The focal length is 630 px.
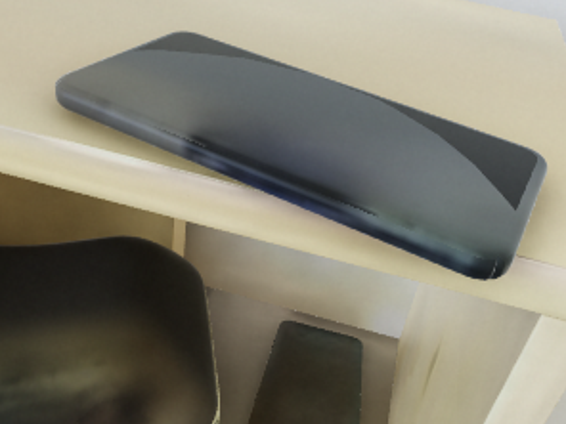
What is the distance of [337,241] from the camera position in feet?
0.581

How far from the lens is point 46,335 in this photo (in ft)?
1.088

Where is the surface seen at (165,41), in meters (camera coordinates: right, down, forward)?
(-0.042, -0.062, 0.232)

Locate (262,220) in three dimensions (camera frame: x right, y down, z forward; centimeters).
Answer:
(-0.6, 0.3, 17.9)

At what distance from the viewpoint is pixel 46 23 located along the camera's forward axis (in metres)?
0.251

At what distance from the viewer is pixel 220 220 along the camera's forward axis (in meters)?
0.183

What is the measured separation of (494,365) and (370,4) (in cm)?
20.6

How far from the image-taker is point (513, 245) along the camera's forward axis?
0.156m

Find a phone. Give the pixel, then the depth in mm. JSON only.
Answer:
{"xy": [362, 159], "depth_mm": 180}

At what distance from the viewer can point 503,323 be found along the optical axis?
0.212 m

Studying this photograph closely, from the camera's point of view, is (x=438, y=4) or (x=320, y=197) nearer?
(x=320, y=197)

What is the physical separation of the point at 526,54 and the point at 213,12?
0.495 feet

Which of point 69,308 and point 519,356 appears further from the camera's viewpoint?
point 69,308

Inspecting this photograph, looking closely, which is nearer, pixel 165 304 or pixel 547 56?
pixel 547 56

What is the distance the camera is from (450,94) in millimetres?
251

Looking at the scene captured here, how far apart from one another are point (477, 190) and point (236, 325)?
36.3 centimetres

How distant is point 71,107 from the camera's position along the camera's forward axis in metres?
0.192

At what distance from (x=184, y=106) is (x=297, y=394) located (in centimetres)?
31.9
